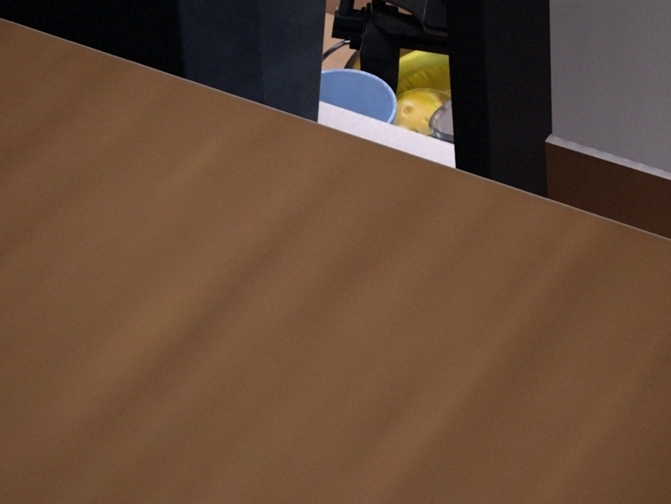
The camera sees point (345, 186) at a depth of 38.6 centimetres.
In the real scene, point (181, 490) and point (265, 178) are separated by 7.9 centimetres, point to point.
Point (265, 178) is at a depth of 39.0 centimetres.
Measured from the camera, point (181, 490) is 33.3 centimetres away.
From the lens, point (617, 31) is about 56.1 centimetres away.
